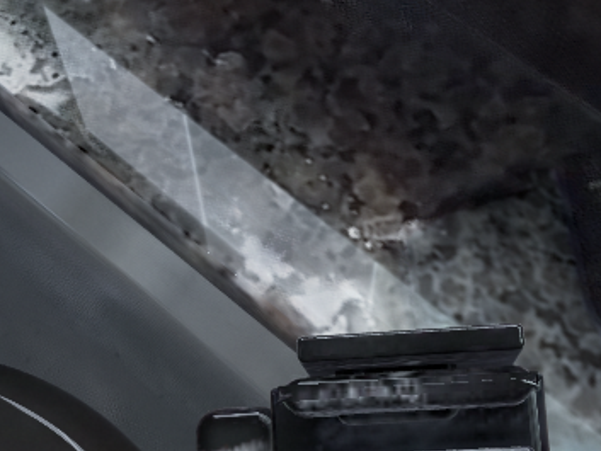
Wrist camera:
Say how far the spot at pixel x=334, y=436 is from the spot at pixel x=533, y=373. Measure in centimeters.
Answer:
Measured point to point, the spot at pixel x=334, y=436 and the spot at pixel x=533, y=373 are 2.0 centimeters apart.
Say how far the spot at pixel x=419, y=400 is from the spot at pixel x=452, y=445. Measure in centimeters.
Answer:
Measured point to point, the spot at pixel x=419, y=400 and the spot at pixel x=452, y=445 are 0.7 centimeters apart.
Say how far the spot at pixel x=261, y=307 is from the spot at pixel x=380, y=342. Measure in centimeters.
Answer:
Measured point to point, the spot at pixel x=261, y=307 and the spot at pixel x=380, y=342 are 18.5 centimeters apart.
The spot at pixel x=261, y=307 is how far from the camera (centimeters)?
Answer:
The camera is separated from the spot at pixel x=261, y=307 by 28.1 centimeters.
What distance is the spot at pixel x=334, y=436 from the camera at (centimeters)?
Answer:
The distance from the camera to the spot at pixel x=334, y=436 is 10.2 centimeters.
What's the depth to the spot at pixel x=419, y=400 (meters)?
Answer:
The camera sees the spot at pixel x=419, y=400 at a depth of 0.097 meters.
